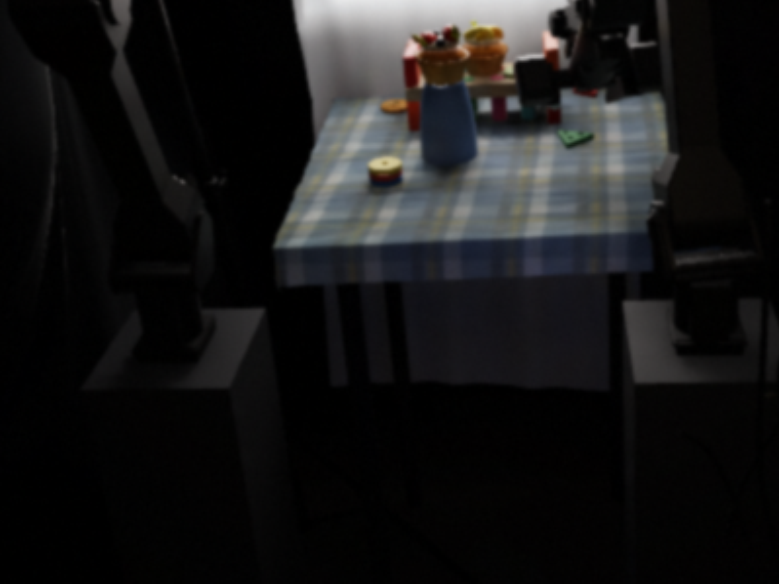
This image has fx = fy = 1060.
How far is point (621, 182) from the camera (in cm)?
130.2
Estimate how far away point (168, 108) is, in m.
1.743
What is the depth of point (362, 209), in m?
1.283
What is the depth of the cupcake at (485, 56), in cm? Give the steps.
Real size ≈ 7.2 cm
Edges: (485, 25), (485, 76)
Size in pixels = 76 - 25 = 51 px
Distance from the camera = focal length × real size / size in pixels = 1060 × 7.2 / 51 = 149.6 cm
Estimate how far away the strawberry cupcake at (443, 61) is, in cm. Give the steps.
Real size ≈ 7.1 cm
Edges: (435, 31), (450, 83)
Size in pixels = √((450 - 435)² + (83 - 31)²) = 54 px
Distance from the camera = focal length × real size / size in pixels = 1060 × 7.1 / 54 = 139.4 cm
